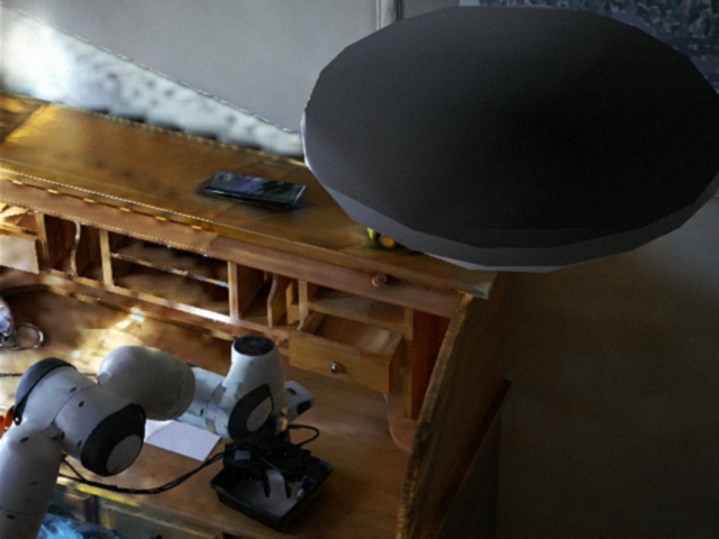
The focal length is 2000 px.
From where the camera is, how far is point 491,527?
4171 millimetres

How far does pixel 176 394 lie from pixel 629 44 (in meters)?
1.51

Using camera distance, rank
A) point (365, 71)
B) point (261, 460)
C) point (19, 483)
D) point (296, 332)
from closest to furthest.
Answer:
point (365, 71) → point (19, 483) → point (261, 460) → point (296, 332)

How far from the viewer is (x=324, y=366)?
3.72 m

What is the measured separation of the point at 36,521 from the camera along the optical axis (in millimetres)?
2960

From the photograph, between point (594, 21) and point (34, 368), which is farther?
point (34, 368)

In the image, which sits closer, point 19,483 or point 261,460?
point 19,483

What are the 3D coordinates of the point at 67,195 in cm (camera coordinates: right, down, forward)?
(-55.3, -14.0, 378.5)

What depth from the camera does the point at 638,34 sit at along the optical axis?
5.627 ft

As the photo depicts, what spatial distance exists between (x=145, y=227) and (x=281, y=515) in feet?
1.95

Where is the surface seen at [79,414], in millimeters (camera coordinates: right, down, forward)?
(-412, 214, 2937)

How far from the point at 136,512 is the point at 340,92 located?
7.260ft

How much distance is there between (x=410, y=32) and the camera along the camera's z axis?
67.75 inches

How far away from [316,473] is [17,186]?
794 millimetres

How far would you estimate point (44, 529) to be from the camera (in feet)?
11.65

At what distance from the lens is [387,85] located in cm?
165.9

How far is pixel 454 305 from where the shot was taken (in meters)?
3.56
